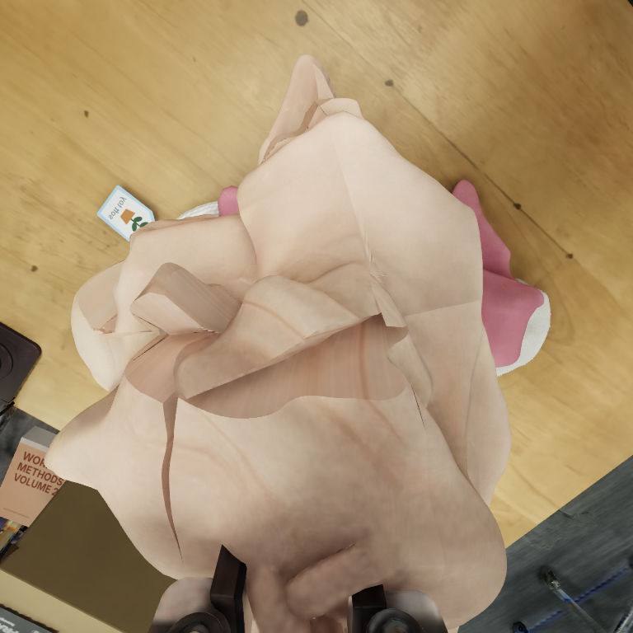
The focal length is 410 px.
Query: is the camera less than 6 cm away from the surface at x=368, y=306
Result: no
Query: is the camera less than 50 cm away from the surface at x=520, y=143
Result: yes
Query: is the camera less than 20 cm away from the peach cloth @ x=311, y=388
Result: yes
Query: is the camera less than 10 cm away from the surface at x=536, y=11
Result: no
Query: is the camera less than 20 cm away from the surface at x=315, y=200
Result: yes
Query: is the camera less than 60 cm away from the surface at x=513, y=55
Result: yes
